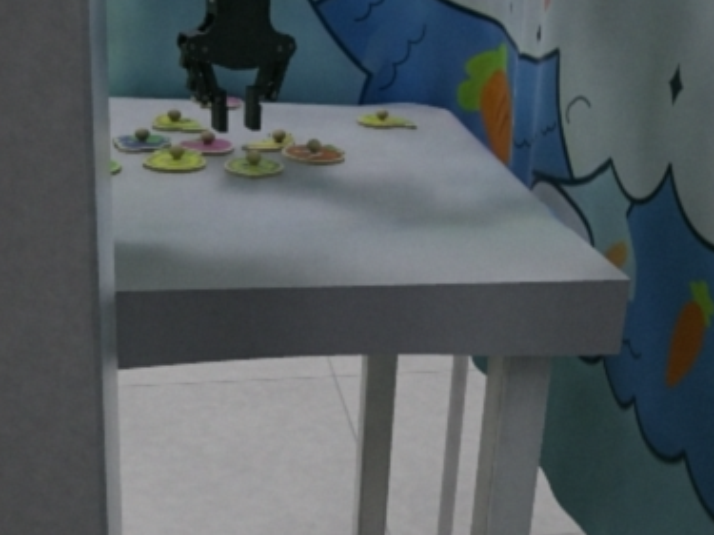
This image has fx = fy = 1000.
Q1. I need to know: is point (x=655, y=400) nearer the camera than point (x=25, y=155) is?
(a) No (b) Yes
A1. a

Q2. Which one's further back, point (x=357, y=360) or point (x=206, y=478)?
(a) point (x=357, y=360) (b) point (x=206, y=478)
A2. a

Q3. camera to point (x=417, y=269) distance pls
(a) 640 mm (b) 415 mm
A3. a

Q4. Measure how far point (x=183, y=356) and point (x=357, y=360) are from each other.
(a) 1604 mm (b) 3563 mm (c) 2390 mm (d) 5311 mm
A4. a

